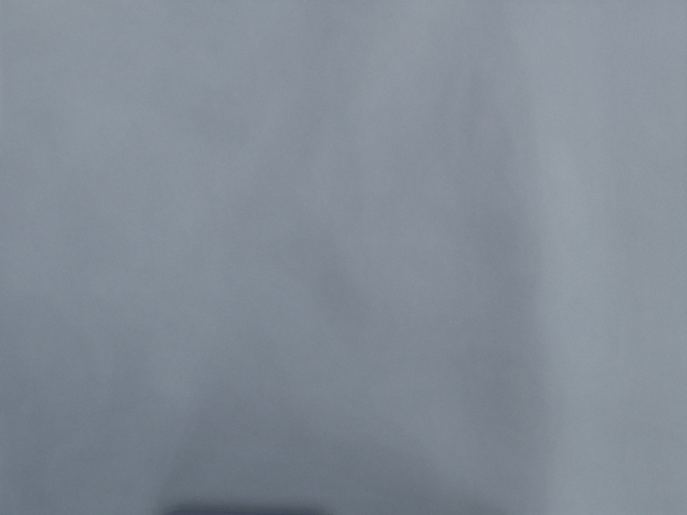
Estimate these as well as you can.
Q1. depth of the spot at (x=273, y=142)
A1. Roughly 6.8 in.

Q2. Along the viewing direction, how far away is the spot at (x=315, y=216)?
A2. Roughly 6.7 in.

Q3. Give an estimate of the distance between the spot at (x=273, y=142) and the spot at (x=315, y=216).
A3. Roughly 0.8 in.

